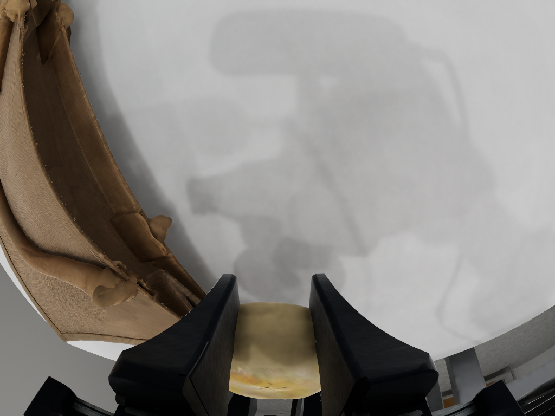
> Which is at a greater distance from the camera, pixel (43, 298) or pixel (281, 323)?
Pixel (43, 298)
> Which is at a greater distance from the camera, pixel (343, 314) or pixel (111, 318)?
Pixel (111, 318)
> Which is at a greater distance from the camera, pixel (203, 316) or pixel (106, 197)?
Pixel (106, 197)
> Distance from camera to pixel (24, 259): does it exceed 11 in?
Nope
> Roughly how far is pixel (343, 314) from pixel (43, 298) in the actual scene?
~12.5 in
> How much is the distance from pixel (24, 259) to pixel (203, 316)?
~7.1 in
